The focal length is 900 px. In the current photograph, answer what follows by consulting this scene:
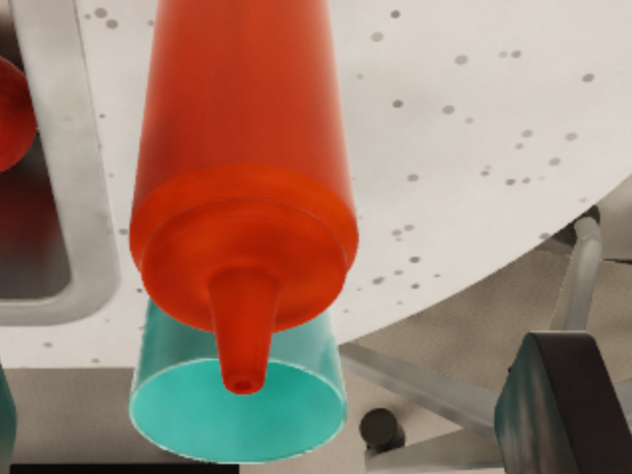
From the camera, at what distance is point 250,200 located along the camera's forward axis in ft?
0.393

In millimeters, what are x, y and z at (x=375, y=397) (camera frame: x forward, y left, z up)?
(1467, -88, -245)

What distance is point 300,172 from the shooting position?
4.84 inches

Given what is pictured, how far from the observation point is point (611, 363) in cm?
141.7

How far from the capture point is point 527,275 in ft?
4.061

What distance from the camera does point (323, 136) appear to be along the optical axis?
13.2 cm

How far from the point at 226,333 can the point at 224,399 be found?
0.112 m

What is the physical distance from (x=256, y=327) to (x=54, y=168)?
131mm

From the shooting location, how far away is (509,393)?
0.120m

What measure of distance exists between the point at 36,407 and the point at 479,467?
68.1 cm

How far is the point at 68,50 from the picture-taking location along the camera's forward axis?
0.204 m

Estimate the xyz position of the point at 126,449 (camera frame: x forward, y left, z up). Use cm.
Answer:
(157.0, 32.6, -35.7)

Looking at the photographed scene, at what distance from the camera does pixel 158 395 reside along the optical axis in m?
0.217
